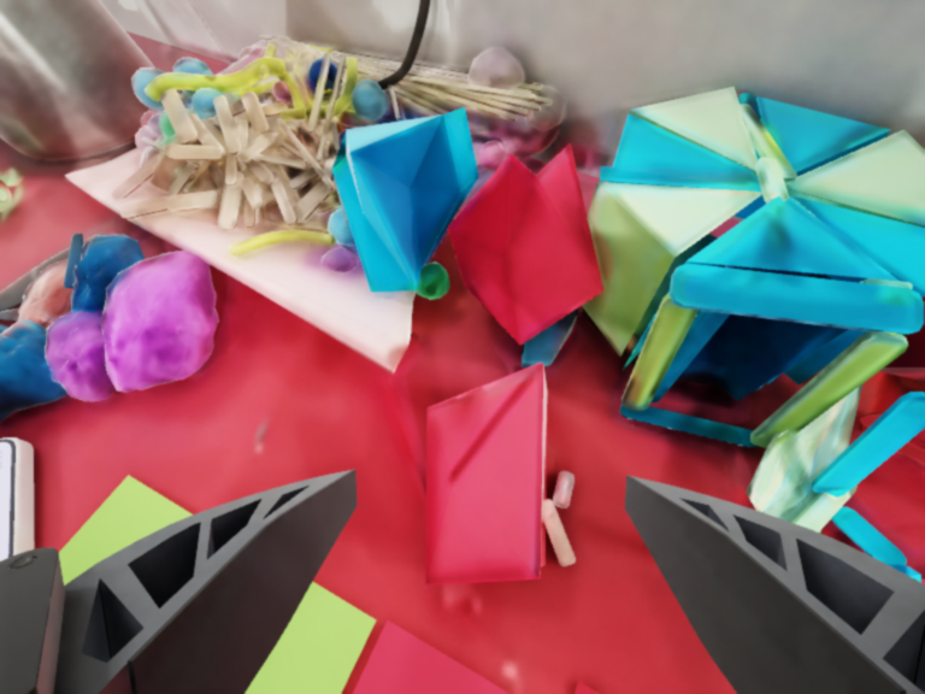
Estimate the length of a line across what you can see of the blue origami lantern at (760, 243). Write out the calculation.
Real size ≈ 17.7 cm
Edge pixels: (714, 439), (794, 106)
Size in the image = √((794 - 714)² + (439 - 106)²) = 342 px
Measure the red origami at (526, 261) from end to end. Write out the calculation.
Real size ≈ 8.6 cm
Edge pixels: (503, 161), (542, 331)
Size in the image = √((542 - 503)² + (331 - 161)²) = 174 px
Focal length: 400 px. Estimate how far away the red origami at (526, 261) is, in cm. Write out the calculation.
Distance = focal length · real size / size in the image = 400 · 8.6 / 174 = 19.8 cm
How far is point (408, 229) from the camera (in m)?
0.232
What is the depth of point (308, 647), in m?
0.167
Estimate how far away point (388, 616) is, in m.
0.174
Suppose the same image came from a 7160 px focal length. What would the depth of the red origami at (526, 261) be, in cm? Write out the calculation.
Distance = focal length · real size / size in the image = 7160 · 8.6 / 174 = 353.9 cm
